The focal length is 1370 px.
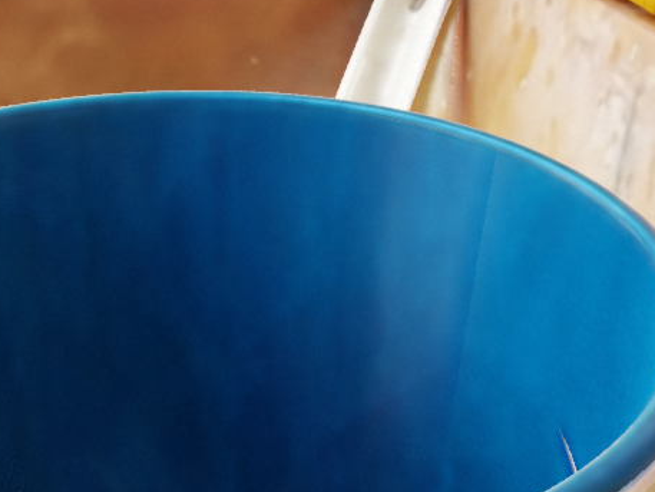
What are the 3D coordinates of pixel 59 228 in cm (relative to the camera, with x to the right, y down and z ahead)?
(-9.8, -0.6, 50.4)

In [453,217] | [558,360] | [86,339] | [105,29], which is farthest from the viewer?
[105,29]

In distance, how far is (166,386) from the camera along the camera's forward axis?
53.4 cm

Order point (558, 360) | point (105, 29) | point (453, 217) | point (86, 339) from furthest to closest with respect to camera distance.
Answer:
point (105, 29) → point (86, 339) → point (453, 217) → point (558, 360)

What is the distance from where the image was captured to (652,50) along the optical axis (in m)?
0.535

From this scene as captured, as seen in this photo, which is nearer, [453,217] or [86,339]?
[453,217]

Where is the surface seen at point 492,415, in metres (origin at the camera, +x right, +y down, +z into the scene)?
(0.058, 0.060, 0.481)

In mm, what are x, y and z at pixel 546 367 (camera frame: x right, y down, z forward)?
(73, 40, 453)

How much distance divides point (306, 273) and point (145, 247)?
0.061 meters

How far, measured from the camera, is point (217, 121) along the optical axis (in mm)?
505

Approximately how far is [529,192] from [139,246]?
0.152m

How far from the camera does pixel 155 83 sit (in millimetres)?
689

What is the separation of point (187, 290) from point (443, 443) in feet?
0.372

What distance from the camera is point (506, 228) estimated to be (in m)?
0.465

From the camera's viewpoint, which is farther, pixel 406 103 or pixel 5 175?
pixel 406 103

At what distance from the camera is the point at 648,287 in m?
0.390

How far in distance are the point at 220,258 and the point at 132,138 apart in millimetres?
57

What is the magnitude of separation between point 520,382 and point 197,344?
0.438ft

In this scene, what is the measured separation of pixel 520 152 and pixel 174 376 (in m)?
0.167

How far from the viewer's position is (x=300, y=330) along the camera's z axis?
1.721 ft

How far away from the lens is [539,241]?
45.3 centimetres

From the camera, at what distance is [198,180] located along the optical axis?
512 millimetres

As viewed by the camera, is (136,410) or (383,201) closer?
(383,201)
